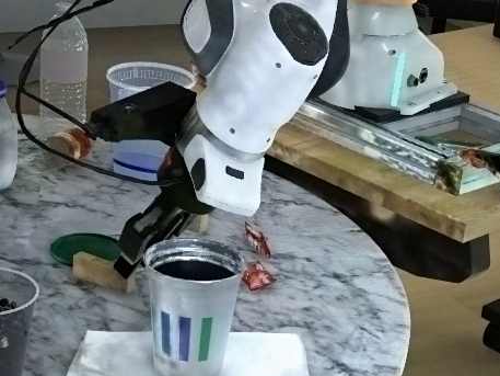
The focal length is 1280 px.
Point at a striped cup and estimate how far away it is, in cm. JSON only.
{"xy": [196, 314], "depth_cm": 121.1}
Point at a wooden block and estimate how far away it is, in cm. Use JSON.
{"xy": [82, 268], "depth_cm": 143.5}
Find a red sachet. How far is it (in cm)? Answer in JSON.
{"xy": [258, 275], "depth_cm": 148.1}
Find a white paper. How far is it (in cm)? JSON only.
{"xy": [127, 373], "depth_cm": 125.4}
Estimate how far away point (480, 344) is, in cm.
302.7
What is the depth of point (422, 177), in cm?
170.6
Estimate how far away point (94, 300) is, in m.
1.398
